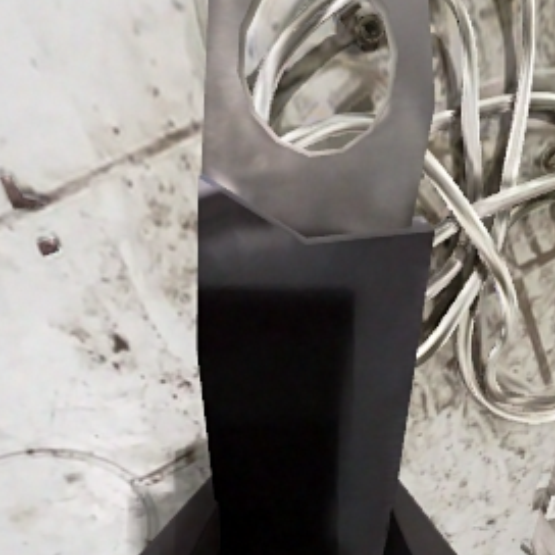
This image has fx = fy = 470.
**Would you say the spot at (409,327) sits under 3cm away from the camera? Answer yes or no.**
No.

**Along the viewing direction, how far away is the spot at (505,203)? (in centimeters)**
16cm.

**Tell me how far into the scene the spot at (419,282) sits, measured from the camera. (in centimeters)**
7cm.

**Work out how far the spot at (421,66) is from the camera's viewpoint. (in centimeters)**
6cm.

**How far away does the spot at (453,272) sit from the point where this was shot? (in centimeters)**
18cm.

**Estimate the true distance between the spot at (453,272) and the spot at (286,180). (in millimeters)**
129mm.

